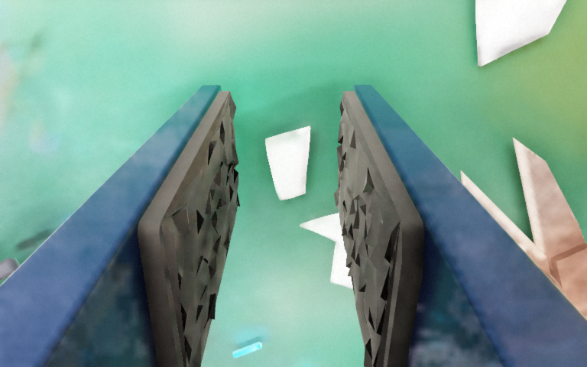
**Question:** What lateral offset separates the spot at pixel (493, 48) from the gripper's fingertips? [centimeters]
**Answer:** Right: 4.3 centimeters

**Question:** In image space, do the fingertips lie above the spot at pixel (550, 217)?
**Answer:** Yes

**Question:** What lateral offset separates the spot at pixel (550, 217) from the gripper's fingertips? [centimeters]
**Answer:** Right: 6.3 centimeters

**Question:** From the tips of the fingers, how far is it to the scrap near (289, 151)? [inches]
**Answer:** Roughly 0.4 inches

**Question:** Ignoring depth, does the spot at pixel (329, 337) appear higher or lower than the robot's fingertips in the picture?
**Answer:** Lower

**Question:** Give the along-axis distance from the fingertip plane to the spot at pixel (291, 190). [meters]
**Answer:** Roughly 0.009 meters

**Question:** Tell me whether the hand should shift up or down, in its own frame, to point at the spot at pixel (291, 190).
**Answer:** Down

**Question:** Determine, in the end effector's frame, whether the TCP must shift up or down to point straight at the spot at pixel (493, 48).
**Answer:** Up

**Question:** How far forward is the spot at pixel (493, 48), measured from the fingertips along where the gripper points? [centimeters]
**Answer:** Roughly 1.0 centimeters

